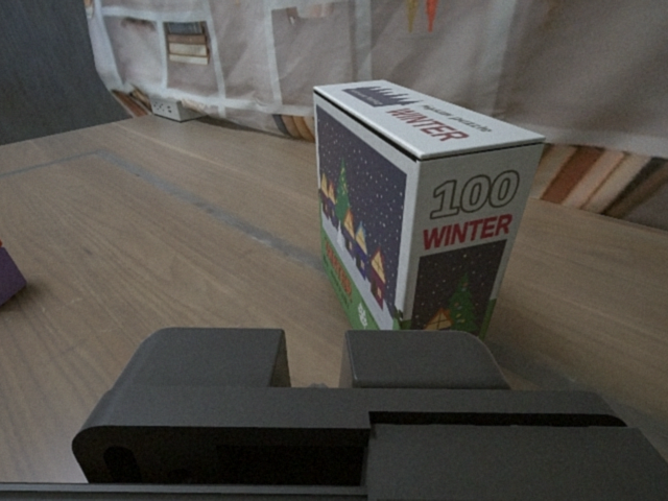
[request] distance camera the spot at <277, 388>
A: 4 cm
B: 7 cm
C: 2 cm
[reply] A
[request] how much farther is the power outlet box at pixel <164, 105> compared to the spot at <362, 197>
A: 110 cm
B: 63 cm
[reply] B
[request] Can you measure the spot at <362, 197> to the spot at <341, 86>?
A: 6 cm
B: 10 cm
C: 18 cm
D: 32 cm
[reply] B
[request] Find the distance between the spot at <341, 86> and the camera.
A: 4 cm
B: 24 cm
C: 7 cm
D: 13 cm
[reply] B
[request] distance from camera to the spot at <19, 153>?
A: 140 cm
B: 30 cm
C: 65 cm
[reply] C
